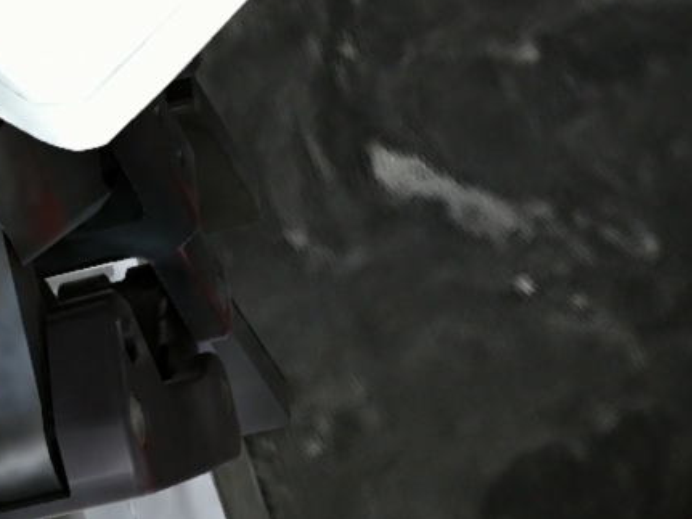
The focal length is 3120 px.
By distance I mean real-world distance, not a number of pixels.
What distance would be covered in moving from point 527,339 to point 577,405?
0.014 metres

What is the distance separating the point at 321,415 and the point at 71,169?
0.131 m

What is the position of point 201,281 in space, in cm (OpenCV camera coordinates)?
(-1.8, 0.3, 39.4)

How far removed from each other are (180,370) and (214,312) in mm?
16

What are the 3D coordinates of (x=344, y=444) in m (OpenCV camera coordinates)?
(0.000, 0.028, 0.475)

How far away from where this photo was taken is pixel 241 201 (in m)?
0.453

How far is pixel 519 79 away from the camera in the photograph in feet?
1.679

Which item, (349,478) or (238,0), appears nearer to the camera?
(238,0)

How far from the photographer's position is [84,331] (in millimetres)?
344

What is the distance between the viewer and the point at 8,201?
13.24 inches

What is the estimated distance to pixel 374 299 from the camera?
48.8 cm

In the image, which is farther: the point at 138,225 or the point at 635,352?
the point at 635,352

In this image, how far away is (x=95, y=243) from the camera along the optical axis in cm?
38.3

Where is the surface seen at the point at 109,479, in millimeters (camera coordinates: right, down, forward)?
(-26, 24, 340)

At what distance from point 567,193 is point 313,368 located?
5.3cm

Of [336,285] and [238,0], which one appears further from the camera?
[336,285]

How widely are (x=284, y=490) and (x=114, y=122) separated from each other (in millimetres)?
230

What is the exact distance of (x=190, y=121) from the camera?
0.430 m

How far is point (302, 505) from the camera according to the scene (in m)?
0.469

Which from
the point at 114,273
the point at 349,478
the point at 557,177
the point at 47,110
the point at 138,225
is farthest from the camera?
the point at 114,273

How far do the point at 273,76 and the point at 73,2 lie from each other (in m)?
0.274

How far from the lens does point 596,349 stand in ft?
1.596

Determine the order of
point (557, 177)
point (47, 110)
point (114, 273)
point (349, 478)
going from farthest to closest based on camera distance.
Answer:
point (114, 273), point (557, 177), point (349, 478), point (47, 110)
